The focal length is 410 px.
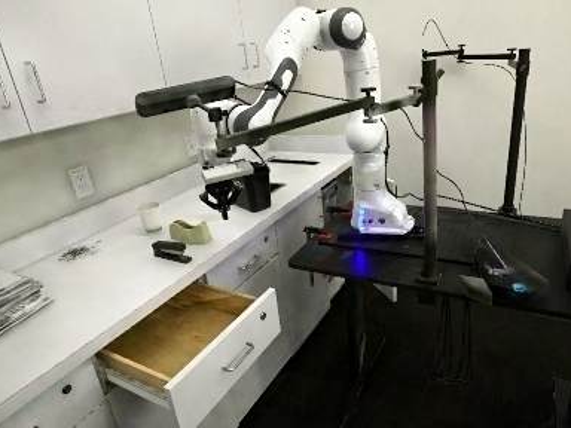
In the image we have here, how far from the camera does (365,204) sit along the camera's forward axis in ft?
4.52

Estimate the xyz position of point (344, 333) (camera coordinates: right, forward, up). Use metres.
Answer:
(0.318, 2.185, -0.646)

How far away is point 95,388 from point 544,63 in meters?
2.03

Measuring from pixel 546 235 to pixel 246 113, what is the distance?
1.05 metres

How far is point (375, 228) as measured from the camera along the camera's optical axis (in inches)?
54.70

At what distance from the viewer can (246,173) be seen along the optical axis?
1.10 m

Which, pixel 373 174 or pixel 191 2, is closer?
pixel 373 174

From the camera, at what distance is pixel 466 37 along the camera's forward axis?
5.962ft

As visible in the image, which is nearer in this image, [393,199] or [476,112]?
[393,199]

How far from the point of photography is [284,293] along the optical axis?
1824 mm

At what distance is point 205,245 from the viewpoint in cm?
141.8

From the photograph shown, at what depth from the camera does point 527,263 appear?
1172 millimetres

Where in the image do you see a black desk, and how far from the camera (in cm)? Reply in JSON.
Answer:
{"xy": [451, 245], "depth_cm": 129.8}

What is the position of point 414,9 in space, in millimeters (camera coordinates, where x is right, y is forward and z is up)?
(604, 1886, 959)

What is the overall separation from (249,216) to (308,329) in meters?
0.78

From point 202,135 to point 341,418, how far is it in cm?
121.4

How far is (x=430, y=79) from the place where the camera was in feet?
3.05

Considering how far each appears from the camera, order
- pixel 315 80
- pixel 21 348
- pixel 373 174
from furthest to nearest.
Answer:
pixel 315 80
pixel 373 174
pixel 21 348
